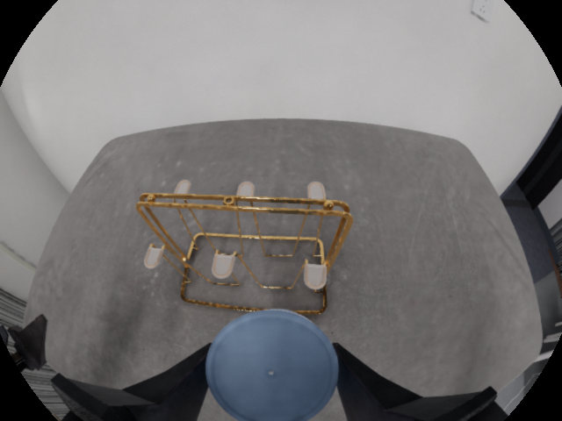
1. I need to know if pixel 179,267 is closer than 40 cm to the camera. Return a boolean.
True
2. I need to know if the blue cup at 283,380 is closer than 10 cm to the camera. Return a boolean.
True
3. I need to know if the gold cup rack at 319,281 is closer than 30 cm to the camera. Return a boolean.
True
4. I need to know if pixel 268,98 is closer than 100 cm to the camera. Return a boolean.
True
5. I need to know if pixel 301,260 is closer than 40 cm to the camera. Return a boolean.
True
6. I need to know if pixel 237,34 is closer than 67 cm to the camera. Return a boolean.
True
